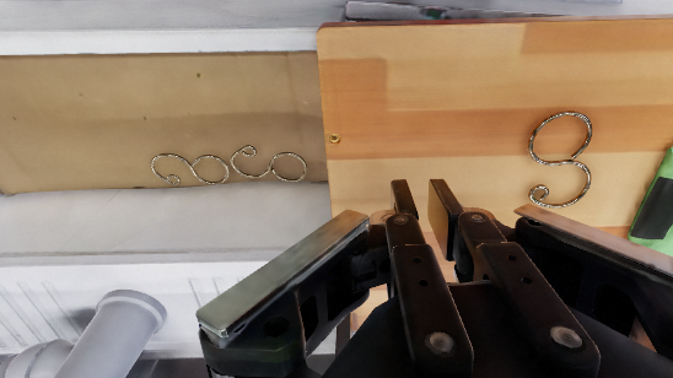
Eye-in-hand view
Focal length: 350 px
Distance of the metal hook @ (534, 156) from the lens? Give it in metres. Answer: Approximately 0.20m.
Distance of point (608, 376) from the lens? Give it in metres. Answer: Approximately 0.07m.
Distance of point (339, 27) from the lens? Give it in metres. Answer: Approximately 0.17m.
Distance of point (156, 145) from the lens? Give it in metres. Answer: Approximately 0.33m.
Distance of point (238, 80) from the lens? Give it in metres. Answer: Approximately 0.28m.
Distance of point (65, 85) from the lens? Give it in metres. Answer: Approximately 0.29m.
